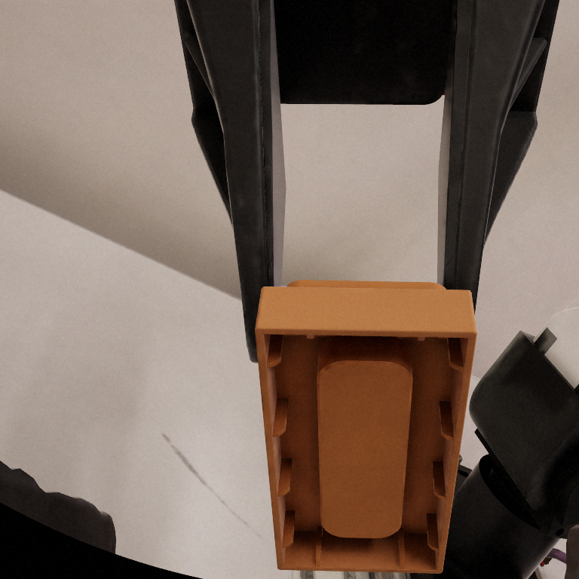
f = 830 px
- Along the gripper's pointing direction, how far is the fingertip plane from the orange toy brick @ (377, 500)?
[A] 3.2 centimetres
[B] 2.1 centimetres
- [A] 3.2 centimetres
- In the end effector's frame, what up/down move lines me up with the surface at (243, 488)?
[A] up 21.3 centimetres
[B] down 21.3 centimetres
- [B] down 21.3 centimetres
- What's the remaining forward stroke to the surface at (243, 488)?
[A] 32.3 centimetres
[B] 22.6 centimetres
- [A] 32.3 centimetres
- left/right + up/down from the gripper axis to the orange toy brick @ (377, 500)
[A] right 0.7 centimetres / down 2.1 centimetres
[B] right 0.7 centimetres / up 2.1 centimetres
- [A] right 0.7 centimetres / down 2.1 centimetres
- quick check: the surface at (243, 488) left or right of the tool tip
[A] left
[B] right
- [A] left
